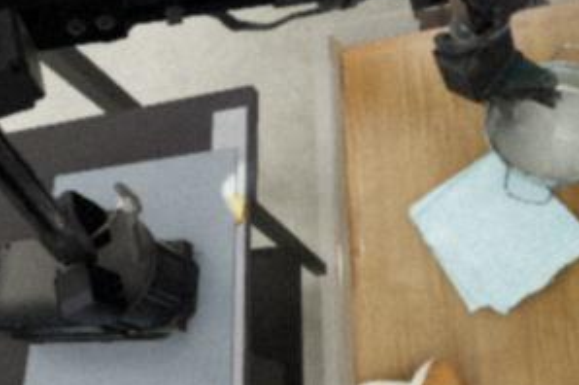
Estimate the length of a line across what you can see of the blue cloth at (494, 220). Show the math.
Actual size ≈ 12.1 cm
Endpoints: (461, 171), (540, 289)
Apparent size = √((540 − 461)² + (289 − 171)²) = 142 px
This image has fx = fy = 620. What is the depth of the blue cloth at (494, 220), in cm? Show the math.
Distance from the camera = focal length × actual size ÷ apparent size = 620 × 12.1 ÷ 142 = 52.8 cm
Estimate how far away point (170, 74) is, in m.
1.66
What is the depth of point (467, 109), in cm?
59.6
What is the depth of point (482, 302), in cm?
52.0
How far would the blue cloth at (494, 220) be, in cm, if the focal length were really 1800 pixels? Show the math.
Distance from the camera = focal length × actual size ÷ apparent size = 1800 × 12.1 ÷ 142 = 153.4 cm
